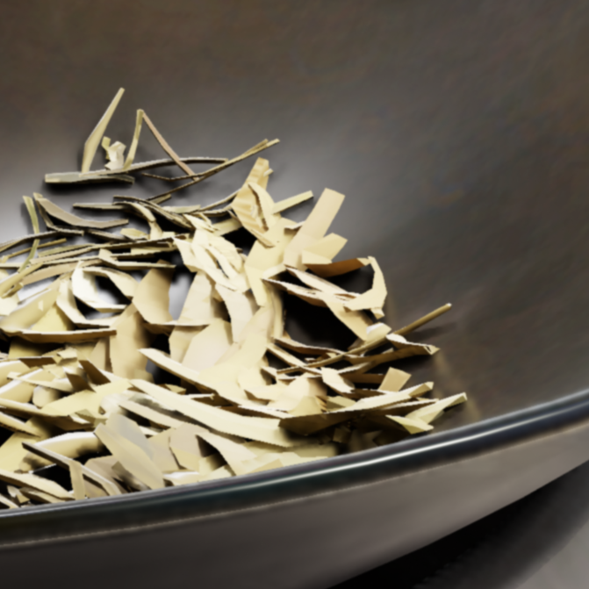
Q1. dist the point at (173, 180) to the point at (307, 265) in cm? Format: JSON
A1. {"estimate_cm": 5.5}

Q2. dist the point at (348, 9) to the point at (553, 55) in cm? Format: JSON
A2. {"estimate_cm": 6.9}

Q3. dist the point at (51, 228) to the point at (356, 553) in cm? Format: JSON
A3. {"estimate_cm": 26.7}

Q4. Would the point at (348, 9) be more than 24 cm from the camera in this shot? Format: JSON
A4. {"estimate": true}

